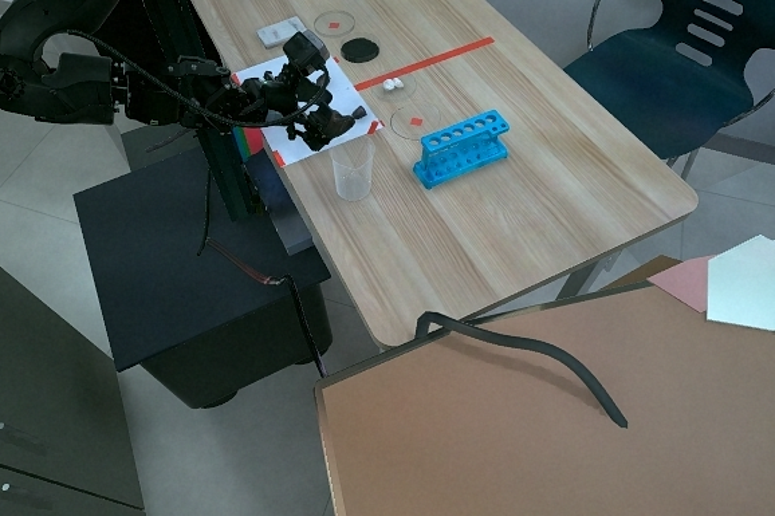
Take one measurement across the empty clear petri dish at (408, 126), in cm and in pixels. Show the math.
Physical size ≈ 9.7 cm
Edge pixels: (390, 119), (441, 119)
Size in pixels = 441 - 390 = 51 px
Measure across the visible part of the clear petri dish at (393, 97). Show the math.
Physical size ≈ 9.5 cm
Edge pixels: (370, 86), (416, 86)
Size in pixels = 416 - 370 = 46 px
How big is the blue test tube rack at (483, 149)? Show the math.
Physical size ≈ 17.4 cm
Edge pixels: (413, 168), (509, 128)
Size in pixels = √((509 - 413)² + (168 - 128)²) = 104 px
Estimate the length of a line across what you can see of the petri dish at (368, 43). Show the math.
Physical size ≈ 8.9 cm
Edge pixels: (339, 48), (380, 48)
Size in pixels = 380 - 339 = 41 px
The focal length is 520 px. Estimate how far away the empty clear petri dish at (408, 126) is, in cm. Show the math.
Distance from the camera = focal length · physical size / size in pixels = 520 · 9.7 / 51 = 98.9 cm
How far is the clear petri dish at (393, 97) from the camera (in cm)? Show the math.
Distance from the camera = focal length · physical size / size in pixels = 520 · 9.5 / 46 = 107.4 cm
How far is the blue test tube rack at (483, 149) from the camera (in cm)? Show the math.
Distance from the camera = focal length · physical size / size in pixels = 520 · 17.4 / 104 = 87.0 cm
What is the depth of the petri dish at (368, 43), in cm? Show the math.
Distance from the camera = focal length · physical size / size in pixels = 520 · 8.9 / 41 = 112.9 cm
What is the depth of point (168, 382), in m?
1.213
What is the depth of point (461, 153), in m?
0.937
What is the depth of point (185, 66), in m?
0.607
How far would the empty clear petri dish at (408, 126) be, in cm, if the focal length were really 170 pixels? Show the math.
Distance from the camera = focal length · physical size / size in pixels = 170 · 9.7 / 51 = 32.3 cm
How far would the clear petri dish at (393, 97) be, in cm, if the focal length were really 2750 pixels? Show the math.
Distance from the camera = focal length · physical size / size in pixels = 2750 · 9.5 / 46 = 567.9 cm
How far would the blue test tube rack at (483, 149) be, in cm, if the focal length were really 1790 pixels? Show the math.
Distance from the camera = focal length · physical size / size in pixels = 1790 · 17.4 / 104 = 299.5 cm
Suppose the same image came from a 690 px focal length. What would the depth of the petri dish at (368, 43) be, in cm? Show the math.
Distance from the camera = focal length · physical size / size in pixels = 690 · 8.9 / 41 = 149.8 cm
